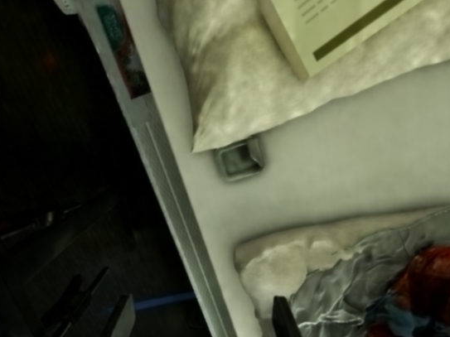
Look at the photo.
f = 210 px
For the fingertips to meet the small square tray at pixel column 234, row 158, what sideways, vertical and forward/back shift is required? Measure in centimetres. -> Right 3.5 centimeters, up 7.0 centimeters and forward 13.4 centimeters
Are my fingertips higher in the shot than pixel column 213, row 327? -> Yes
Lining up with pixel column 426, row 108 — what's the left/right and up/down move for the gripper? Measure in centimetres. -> Right 24.4 centimeters and up 12.4 centimeters
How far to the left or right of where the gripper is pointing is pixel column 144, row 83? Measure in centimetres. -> Left 11.7 centimeters
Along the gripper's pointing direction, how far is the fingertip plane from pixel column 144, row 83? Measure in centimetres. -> 34.0 centimeters
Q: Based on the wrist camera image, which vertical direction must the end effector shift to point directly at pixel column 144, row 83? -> Up
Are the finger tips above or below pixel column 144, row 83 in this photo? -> Below
